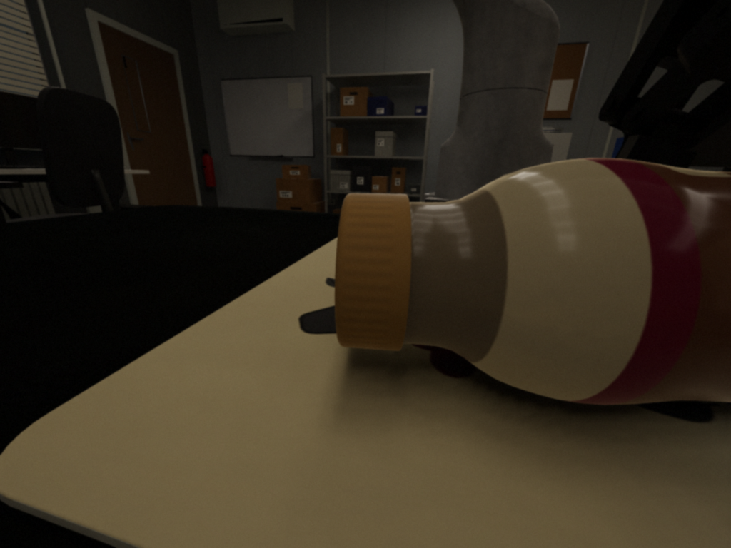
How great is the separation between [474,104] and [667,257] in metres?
0.41

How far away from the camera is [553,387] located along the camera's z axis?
60 mm

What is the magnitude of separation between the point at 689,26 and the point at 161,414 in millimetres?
211

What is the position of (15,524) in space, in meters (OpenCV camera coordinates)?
(-0.058, 0.042, 0.049)

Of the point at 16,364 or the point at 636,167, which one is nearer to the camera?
the point at 636,167

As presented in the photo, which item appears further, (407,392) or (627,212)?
(407,392)

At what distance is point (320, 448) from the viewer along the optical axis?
60 mm

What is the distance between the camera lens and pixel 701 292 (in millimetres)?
47

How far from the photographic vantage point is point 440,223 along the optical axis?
6.2 centimetres

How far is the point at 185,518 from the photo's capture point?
0.05 metres

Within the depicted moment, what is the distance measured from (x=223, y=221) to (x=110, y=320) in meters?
0.23

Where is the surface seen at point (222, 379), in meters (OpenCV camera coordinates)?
(-0.038, 0.028, 0.078)

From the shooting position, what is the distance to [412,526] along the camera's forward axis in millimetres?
47

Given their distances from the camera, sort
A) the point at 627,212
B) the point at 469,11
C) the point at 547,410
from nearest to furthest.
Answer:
the point at 627,212
the point at 547,410
the point at 469,11

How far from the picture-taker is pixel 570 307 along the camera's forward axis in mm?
50

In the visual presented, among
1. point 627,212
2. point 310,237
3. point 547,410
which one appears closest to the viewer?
point 627,212

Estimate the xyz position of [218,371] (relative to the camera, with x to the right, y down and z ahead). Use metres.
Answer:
(-0.041, 0.027, 0.082)

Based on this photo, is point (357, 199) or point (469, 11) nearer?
point (357, 199)

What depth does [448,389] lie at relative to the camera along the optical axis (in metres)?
0.08

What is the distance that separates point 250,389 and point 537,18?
1.520 feet

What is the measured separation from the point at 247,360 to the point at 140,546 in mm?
45

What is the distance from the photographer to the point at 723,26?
0.08 meters

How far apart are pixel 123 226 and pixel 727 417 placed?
39.3 centimetres
